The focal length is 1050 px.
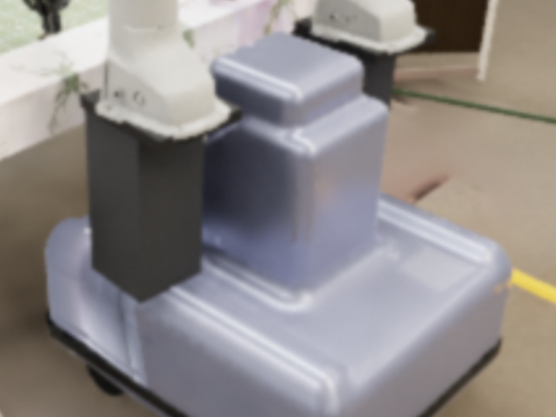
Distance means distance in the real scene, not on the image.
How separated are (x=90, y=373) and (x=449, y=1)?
1.858 metres

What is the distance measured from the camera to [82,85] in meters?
1.824

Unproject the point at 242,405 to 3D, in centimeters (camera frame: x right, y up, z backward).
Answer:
(-6.0, -33.0, -177.8)

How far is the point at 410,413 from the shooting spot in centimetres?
189.8

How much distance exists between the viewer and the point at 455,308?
6.264 feet

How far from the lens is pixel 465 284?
1.953 meters

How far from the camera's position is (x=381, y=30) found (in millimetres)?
1901

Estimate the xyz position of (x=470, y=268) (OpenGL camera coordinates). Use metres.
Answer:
(0.356, -0.112, -1.991)

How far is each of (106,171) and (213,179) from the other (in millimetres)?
225

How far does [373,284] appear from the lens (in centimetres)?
193.1

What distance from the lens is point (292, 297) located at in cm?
186.2

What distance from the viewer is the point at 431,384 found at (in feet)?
6.317

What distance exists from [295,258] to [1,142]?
53.7 centimetres

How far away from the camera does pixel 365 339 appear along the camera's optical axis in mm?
1796

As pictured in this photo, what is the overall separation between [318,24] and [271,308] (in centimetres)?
53.9

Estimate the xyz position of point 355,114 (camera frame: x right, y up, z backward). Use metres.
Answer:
(0.132, 0.162, -1.822)
